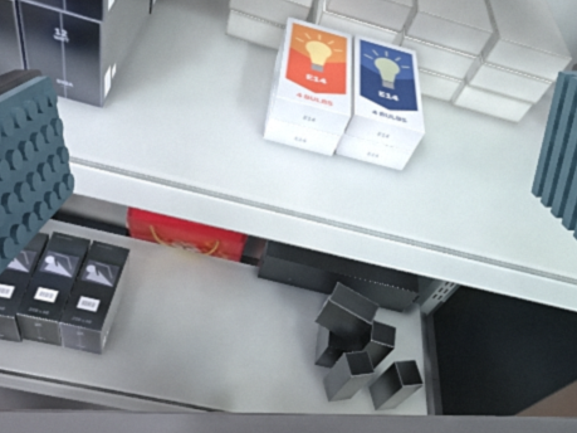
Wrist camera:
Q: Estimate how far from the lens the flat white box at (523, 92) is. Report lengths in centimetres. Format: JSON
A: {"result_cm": 69.7}
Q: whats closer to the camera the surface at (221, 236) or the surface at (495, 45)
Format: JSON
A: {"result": "surface at (495, 45)"}
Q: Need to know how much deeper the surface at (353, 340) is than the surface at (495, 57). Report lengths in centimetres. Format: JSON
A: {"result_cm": 39.8}
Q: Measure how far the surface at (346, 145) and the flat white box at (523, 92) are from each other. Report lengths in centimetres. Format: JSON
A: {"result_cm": 26.8}
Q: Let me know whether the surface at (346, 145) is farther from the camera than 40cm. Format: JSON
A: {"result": true}
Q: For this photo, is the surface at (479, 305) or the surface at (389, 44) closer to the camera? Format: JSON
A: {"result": "surface at (389, 44)"}
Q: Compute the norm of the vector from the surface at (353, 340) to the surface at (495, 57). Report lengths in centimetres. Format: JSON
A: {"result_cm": 60.2}
